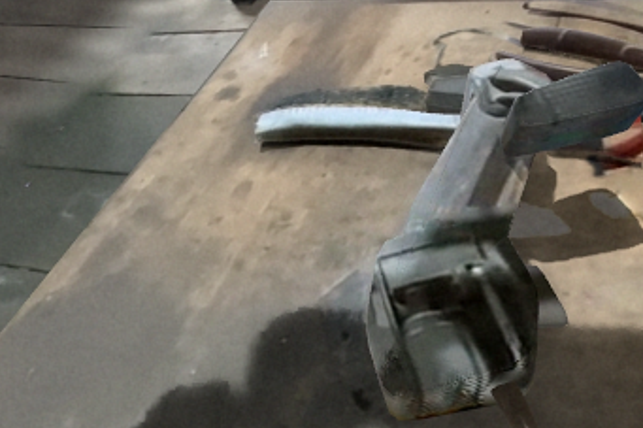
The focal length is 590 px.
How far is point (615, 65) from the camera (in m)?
0.278
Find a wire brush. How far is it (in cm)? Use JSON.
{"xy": [317, 117], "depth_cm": 44.0}
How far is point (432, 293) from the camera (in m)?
0.289
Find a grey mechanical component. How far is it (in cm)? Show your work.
Pixel: (442, 312)
Opposite edges: (422, 420), (551, 81)
Apparent size = √((551 - 422)² + (420 - 81)²) = 363 px
Physical size ≈ 17.2 cm
Distance from the camera = focal length · physical size / apparent size = 590 · 17.2 / 363 = 28.0 cm
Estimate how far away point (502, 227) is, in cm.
29.4
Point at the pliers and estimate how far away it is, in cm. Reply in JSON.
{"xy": [574, 44], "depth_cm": 42.9}
